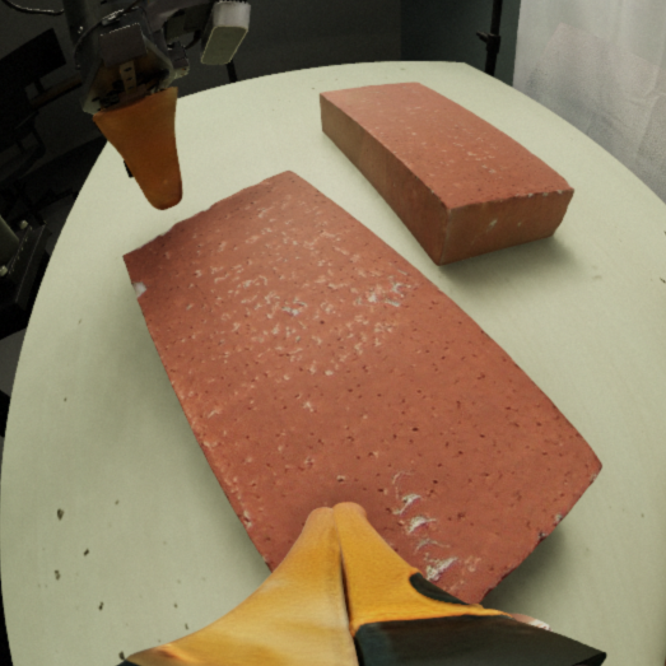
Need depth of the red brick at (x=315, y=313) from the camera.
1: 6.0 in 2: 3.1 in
1
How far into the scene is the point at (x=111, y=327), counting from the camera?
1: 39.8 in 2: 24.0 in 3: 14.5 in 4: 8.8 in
4
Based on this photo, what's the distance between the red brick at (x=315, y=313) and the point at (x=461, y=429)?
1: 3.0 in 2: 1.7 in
1
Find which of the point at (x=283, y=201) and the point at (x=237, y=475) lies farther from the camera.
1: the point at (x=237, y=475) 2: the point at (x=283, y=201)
2
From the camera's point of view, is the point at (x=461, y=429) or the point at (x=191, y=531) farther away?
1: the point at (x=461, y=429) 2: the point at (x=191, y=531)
2
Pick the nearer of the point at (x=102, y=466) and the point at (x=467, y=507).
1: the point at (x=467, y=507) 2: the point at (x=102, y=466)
1
